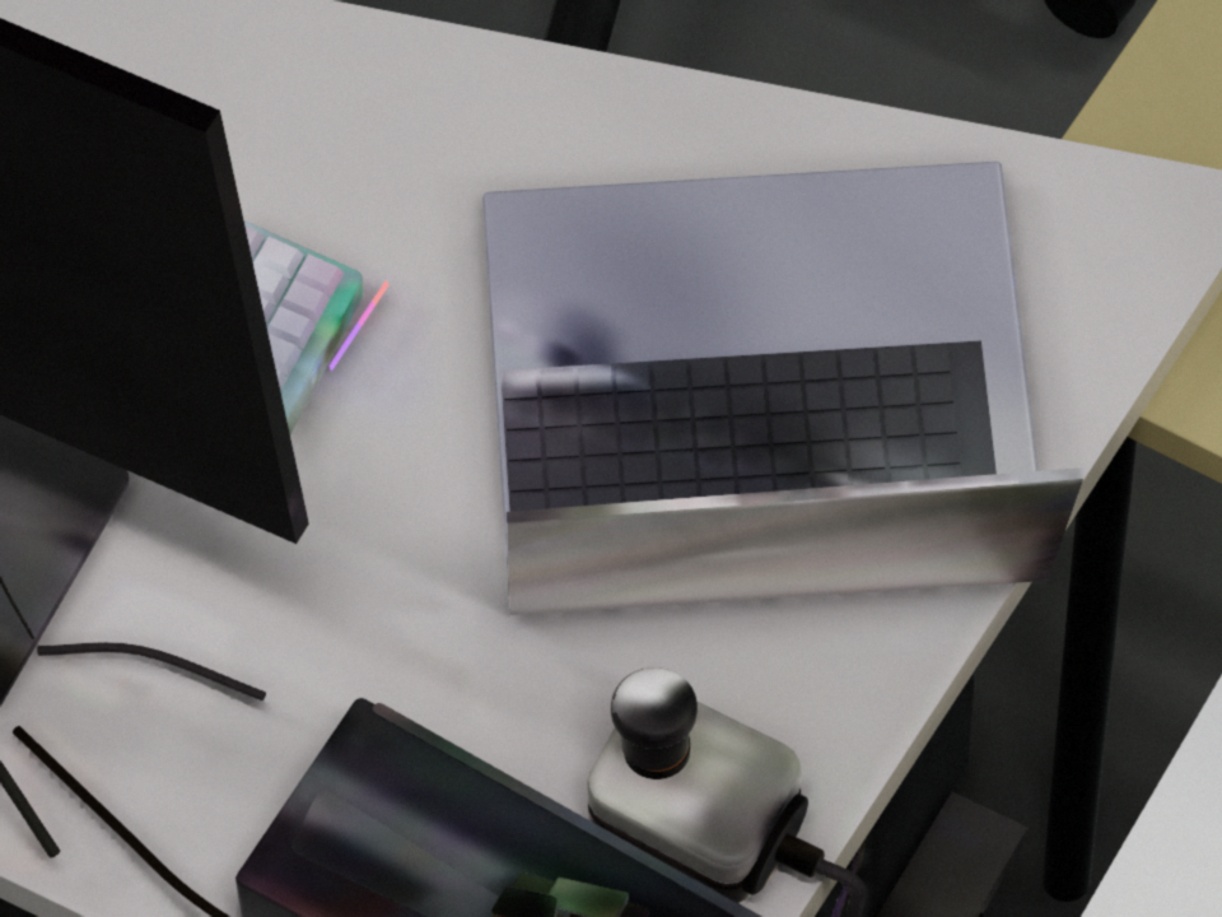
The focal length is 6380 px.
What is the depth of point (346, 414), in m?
3.03
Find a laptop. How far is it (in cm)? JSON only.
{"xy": [778, 462], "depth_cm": 299.5}
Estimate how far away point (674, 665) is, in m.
2.96
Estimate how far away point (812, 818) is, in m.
2.92
